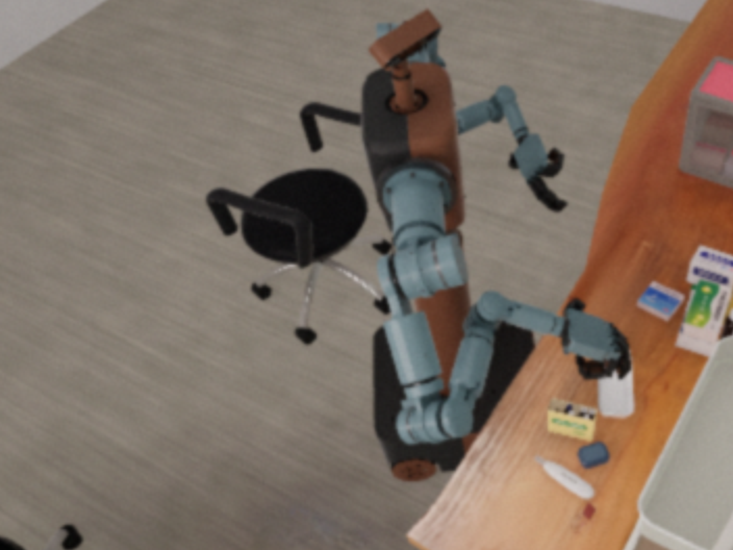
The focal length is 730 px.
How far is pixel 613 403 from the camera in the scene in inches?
61.70

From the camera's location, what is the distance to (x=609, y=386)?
5.243ft

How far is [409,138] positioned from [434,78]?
207 millimetres

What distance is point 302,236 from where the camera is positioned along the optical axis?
237.5 cm

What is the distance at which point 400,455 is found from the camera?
87.38 inches

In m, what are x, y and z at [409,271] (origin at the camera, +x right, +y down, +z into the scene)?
(0.081, -0.005, 1.343)

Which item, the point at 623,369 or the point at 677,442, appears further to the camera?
the point at 623,369

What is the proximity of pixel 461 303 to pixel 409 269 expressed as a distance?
647mm

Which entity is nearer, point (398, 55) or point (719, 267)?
point (398, 55)

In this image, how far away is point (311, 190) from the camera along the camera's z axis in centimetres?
274.5

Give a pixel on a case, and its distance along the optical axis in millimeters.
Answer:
[723, 132], 1864 millimeters

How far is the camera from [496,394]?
2201 mm

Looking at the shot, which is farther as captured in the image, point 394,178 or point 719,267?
point 719,267

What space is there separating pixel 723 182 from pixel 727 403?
98.0 cm

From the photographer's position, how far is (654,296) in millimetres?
1718

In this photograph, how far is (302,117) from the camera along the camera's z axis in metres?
2.787

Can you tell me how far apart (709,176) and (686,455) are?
43.49 inches

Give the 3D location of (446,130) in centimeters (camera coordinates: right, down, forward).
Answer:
(16.4, -28.8, 148.7)
